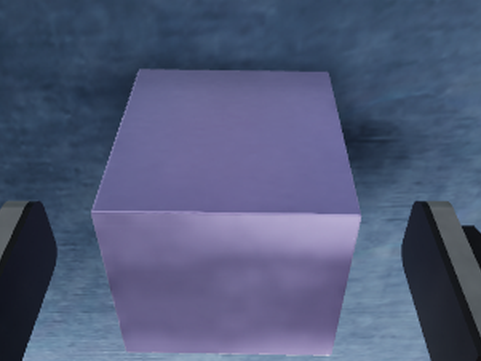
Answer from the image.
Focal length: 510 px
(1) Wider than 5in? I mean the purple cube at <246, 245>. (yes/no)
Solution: No.
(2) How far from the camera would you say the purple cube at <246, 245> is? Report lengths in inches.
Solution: 3.8in.
